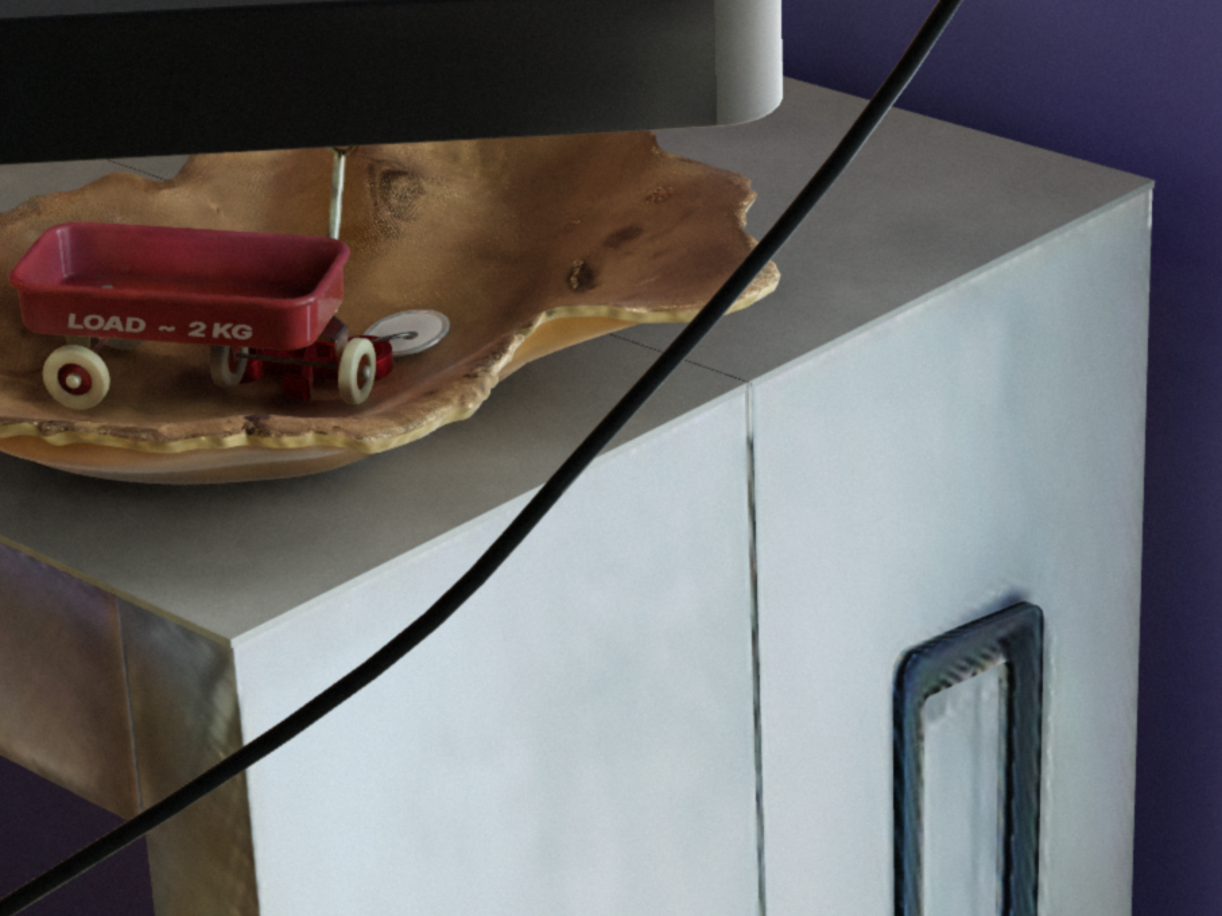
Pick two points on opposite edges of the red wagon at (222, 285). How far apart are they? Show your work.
Actual span: about 10.1 cm
Opposite edges: (19, 302), (343, 275)
Span in the image = sqrt((343 - 19)^2 + (302 - 275)^2) = 325 px
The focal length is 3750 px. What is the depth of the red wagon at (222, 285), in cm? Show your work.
Depth = focal length * actual span / span in the image = 3750 * 10.1 / 325 = 116.5 cm
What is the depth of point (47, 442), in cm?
108.1
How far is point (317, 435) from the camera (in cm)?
106.1
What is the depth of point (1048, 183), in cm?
134.6
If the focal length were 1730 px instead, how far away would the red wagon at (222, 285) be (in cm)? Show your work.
Depth = focal length * actual span / span in the image = 1730 * 10.1 / 325 = 53.8 cm
